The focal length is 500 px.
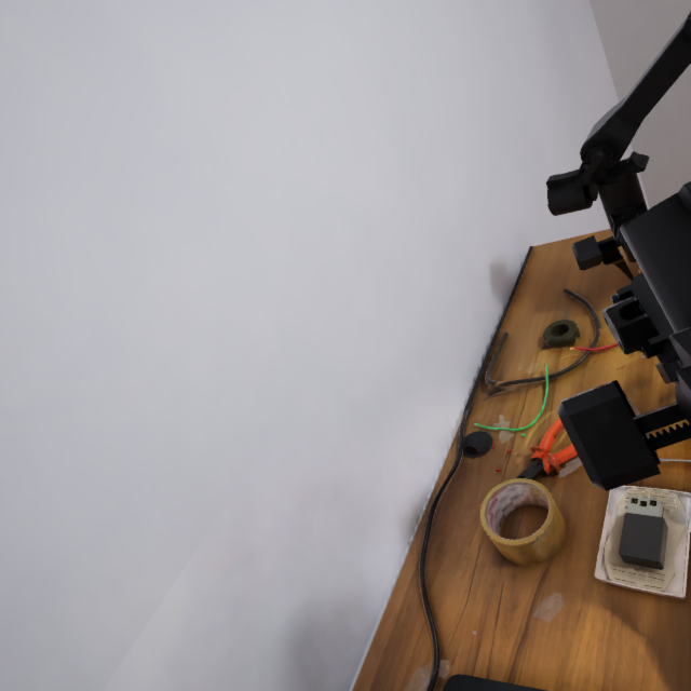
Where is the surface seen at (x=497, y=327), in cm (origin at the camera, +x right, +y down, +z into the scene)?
(30.3, -3.6, 100.1)

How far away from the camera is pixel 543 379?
0.823 m

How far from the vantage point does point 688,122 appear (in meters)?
1.929

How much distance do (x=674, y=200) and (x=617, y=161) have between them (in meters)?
0.622

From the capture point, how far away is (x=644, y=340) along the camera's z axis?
11.46 inches

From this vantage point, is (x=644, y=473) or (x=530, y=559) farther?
(x=530, y=559)

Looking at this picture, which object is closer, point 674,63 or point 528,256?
point 674,63

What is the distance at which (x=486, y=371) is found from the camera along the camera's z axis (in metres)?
0.914

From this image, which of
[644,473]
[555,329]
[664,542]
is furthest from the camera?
[555,329]

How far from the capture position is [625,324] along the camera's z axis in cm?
28.6

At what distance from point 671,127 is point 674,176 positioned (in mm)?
211

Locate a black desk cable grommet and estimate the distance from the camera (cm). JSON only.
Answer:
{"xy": [481, 445], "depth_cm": 80.7}

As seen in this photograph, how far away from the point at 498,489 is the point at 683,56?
1.943 feet

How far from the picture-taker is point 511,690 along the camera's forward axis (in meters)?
0.505

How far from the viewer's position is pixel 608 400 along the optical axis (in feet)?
1.033

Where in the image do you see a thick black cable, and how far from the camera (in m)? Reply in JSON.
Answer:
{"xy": [514, 381], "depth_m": 0.839}

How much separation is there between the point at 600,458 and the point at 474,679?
1.171 feet

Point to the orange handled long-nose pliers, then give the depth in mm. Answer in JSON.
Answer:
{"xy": [541, 459], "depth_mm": 711}

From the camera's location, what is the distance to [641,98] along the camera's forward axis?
673mm

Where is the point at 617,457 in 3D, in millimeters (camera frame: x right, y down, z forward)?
(169, 69, 311)
